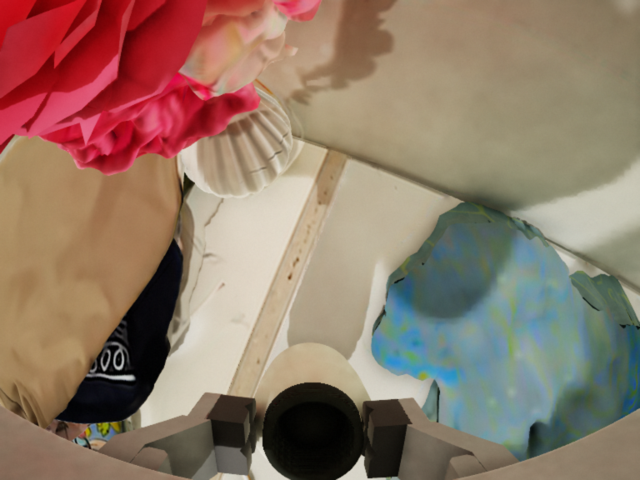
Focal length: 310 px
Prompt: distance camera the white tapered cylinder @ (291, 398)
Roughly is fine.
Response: approx. 3 inches

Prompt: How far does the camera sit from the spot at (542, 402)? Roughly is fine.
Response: approx. 6 inches

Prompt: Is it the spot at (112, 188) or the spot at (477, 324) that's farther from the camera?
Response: the spot at (477, 324)

